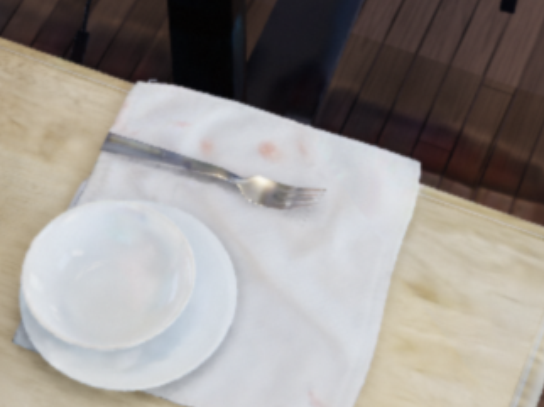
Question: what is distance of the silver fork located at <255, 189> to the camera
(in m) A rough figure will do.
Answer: Its depth is about 1.4 m.

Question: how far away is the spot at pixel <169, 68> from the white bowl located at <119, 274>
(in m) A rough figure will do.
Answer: Around 1.3 m, point to point.

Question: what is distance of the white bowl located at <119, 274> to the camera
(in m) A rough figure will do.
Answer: 1.3 m.

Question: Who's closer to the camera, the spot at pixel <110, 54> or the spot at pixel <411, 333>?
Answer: The spot at pixel <411, 333>, it seems.

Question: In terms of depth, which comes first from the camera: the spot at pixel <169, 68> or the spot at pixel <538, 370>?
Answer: The closer one is the spot at pixel <538, 370>.

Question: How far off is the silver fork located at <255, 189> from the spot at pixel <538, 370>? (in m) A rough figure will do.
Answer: 0.3 m or so.

